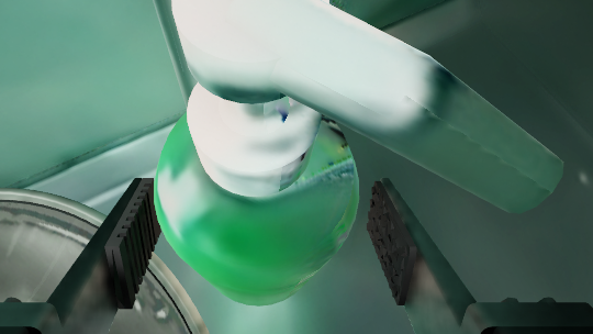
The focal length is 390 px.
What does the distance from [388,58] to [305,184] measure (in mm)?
61

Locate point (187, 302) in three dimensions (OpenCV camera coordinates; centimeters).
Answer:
(-4.5, 5.5, 15.7)

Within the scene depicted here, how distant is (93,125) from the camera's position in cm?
20.3

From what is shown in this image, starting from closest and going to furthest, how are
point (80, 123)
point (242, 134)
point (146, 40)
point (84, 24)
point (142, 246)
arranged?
point (242, 134) → point (142, 246) → point (84, 24) → point (146, 40) → point (80, 123)

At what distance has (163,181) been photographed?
0.114 meters

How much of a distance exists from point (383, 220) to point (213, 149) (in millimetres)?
73

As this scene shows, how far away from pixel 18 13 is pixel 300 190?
0.120 m

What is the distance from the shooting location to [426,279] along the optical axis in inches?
4.16

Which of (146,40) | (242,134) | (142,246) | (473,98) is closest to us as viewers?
(473,98)

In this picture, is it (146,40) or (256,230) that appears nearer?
(256,230)

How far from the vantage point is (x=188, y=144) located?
4.44 inches

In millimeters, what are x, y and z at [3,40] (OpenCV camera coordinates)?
(-110, -47, 135)

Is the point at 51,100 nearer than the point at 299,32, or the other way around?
the point at 299,32

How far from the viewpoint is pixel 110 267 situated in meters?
0.105

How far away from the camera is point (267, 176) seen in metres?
0.086

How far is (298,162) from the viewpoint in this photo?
0.088 meters

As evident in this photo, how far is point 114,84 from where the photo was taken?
184 millimetres

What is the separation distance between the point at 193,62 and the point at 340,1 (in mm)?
187

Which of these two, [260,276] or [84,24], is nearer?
[260,276]

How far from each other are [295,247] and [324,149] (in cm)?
3.0

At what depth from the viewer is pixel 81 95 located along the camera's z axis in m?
0.179

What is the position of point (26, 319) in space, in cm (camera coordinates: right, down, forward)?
(-5.3, 3.0, 7.3)

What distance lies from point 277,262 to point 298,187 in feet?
0.072
